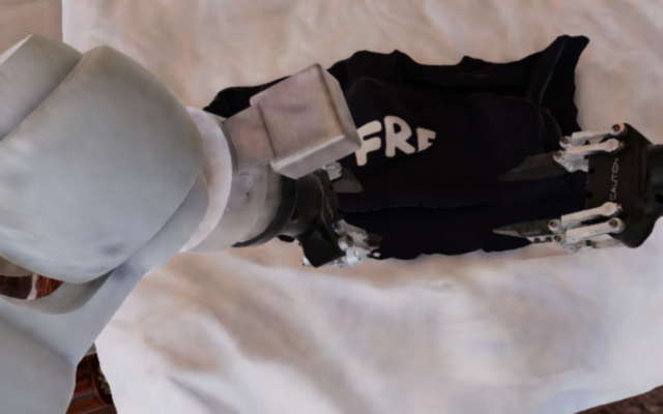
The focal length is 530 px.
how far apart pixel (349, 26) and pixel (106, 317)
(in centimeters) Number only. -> 68.0
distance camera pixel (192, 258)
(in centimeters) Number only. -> 55.3
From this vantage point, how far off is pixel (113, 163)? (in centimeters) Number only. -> 18.1
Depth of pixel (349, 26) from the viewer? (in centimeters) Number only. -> 79.7
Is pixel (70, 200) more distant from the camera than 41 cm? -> no
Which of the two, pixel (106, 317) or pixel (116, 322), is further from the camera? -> pixel (116, 322)
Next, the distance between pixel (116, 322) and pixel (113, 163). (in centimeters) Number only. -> 36.8
